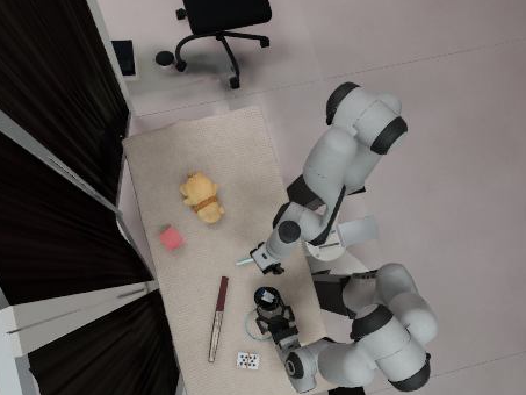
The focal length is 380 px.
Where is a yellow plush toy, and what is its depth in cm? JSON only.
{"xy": [203, 186], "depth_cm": 145.2}
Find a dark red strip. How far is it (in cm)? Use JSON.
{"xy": [221, 301], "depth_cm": 148.6}
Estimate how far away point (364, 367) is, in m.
0.919
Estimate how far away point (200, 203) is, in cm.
145.3
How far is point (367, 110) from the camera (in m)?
0.915
